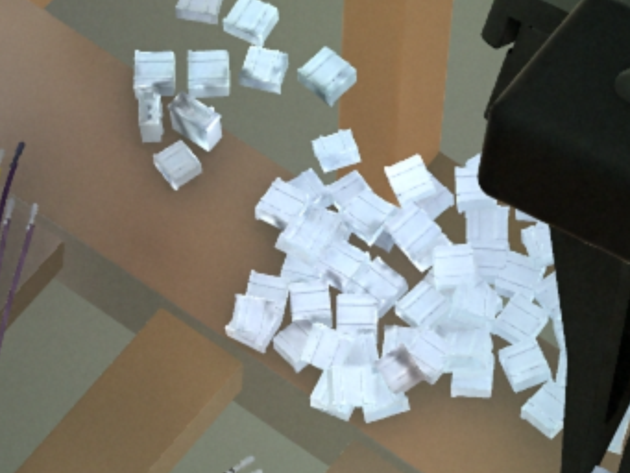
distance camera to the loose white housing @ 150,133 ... 95 cm
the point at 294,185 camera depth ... 94 cm
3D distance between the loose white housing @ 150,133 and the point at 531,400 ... 11 cm
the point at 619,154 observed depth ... 71 cm
